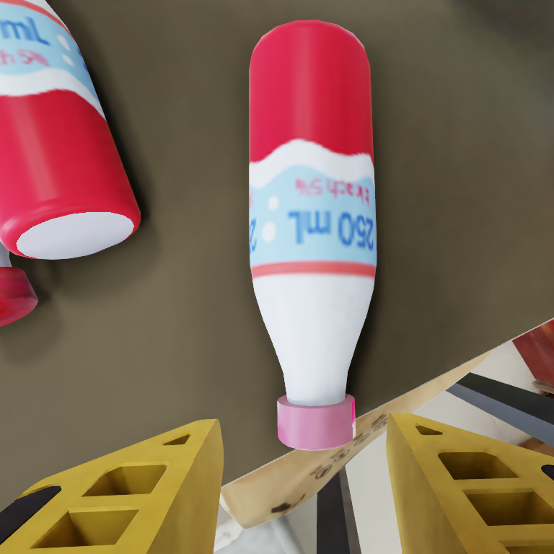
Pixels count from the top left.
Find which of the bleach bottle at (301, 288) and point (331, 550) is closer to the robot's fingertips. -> bleach bottle at (301, 288)
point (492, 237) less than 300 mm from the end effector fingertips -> Yes
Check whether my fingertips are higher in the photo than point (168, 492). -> Yes
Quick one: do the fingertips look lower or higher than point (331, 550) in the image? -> Higher
